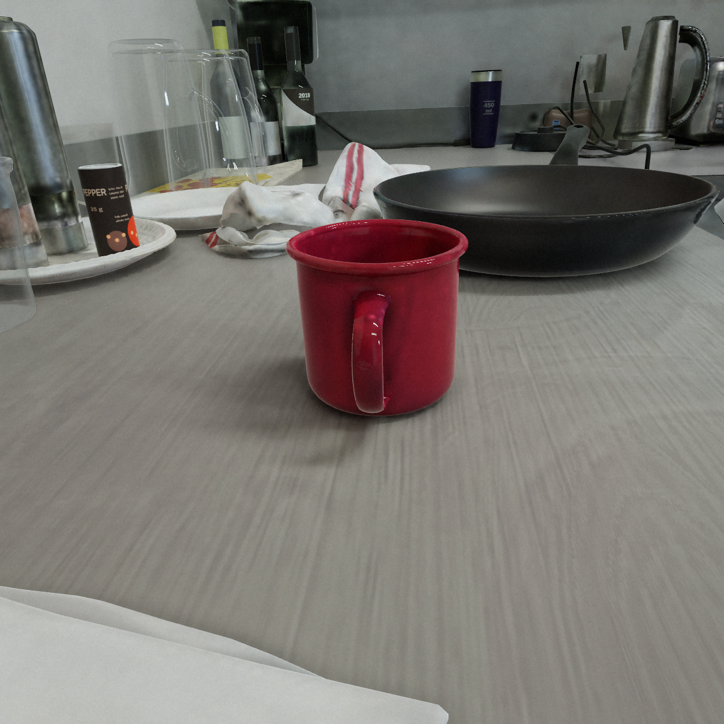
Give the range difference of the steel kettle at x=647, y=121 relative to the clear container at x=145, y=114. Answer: Close to 473 mm.
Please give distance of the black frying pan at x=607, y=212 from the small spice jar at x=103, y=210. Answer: About 531 mm, straight-line.
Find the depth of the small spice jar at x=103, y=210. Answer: Approximately 543 mm.
